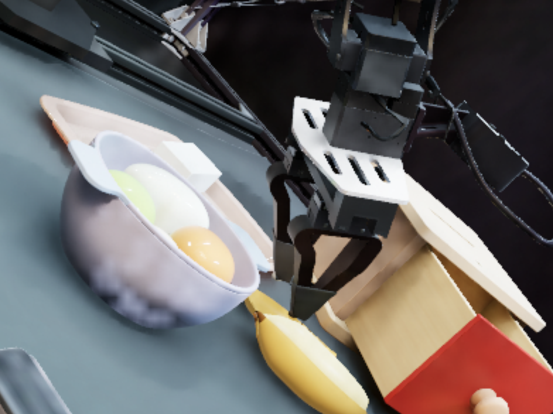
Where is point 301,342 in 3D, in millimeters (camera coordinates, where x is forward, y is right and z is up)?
(686, 15, -82)

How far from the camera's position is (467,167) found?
111.6 centimetres

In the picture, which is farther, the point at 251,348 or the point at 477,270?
the point at 477,270

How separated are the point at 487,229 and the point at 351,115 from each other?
1.430 feet

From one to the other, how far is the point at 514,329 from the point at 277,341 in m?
0.273

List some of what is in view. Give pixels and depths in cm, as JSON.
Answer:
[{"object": "toy banana", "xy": [328, 363], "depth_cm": 69.0}]

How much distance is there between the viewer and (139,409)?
52.1 cm

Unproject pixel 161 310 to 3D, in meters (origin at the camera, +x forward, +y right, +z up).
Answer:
(0.573, -0.058, -0.053)

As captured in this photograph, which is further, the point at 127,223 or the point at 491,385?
the point at 491,385

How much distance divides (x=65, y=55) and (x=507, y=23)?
0.454m

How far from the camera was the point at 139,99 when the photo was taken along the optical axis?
0.977 m

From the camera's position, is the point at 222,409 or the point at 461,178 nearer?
the point at 222,409

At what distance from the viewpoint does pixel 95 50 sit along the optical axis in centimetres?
87.0

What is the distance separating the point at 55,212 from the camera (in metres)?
0.627

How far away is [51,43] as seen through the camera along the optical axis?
0.802 metres

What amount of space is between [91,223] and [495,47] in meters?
0.661

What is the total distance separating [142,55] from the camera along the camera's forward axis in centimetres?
112.5

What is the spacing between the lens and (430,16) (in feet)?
2.223
